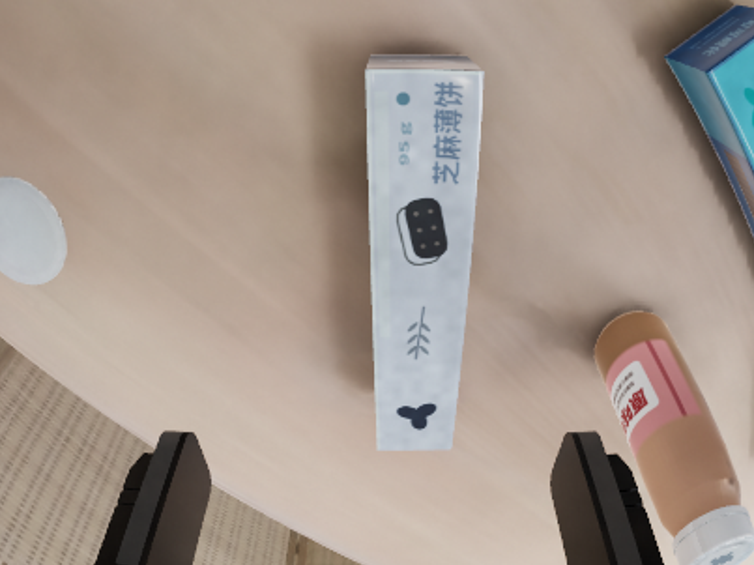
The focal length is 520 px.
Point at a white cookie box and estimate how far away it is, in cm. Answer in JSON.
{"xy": [420, 158], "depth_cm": 19.6}
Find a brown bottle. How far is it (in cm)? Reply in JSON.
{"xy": [659, 399], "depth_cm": 24.3}
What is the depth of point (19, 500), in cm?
79.4
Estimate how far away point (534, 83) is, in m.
0.220
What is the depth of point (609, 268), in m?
0.280
